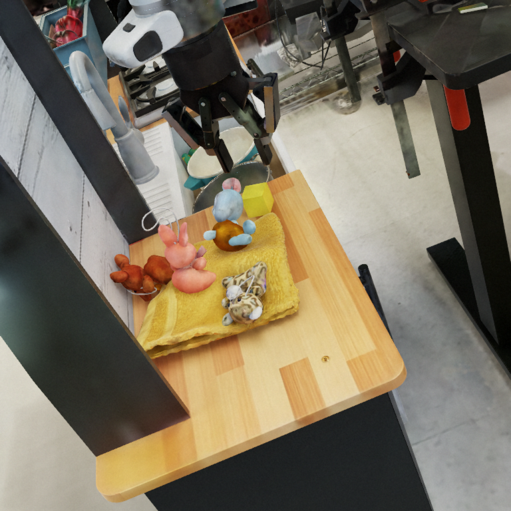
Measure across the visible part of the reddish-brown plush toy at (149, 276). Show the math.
True span ≈ 5.6 cm
Endpoints: (121, 269), (168, 282)
Span in pixels = √((168 - 121)² + (282 - 269)²) = 49 px
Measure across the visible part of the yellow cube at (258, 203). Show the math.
True span ≈ 4.0 cm
Endpoints: (255, 184), (261, 215)
Span in pixels = √((261 - 255)² + (215 - 184)²) = 32 px
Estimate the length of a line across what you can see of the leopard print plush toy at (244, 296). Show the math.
True span ≈ 5.5 cm
Endpoints: (244, 272), (244, 324)
Span in pixels = 324 - 272 = 52 px
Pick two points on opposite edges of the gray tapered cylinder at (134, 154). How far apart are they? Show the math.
True span ≈ 7.8 cm
Endpoints: (123, 135), (150, 180)
Span in pixels = √((150 - 123)² + (180 - 135)²) = 52 px
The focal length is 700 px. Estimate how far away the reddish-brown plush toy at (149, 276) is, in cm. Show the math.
Distance from the camera = focal length · true span / span in pixels = 700 · 5.6 / 49 = 80.0 cm
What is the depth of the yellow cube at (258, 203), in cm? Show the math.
Distance from the camera = focal length · true span / span in pixels = 700 · 4.0 / 32 = 87.5 cm
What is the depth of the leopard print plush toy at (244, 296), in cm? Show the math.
Distance from the camera = focal length · true span / span in pixels = 700 · 5.5 / 52 = 74.0 cm
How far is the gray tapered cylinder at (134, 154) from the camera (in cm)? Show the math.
Distance from the camera = focal length · true span / span in pixels = 700 · 7.8 / 52 = 105.0 cm
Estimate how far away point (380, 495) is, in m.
0.772
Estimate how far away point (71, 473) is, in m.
1.468
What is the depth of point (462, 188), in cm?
108.1
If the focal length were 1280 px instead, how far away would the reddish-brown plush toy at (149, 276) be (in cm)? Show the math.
Distance from the camera = focal length · true span / span in pixels = 1280 · 5.6 / 49 = 146.3 cm
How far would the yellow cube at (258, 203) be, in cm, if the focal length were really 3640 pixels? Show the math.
Distance from the camera = focal length · true span / span in pixels = 3640 · 4.0 / 32 = 455.0 cm
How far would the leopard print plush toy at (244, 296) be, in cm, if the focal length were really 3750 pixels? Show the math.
Distance from the camera = focal length · true span / span in pixels = 3750 · 5.5 / 52 = 396.6 cm
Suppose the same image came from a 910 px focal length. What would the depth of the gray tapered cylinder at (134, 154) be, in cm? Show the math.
Distance from the camera = focal length · true span / span in pixels = 910 · 7.8 / 52 = 136.5 cm
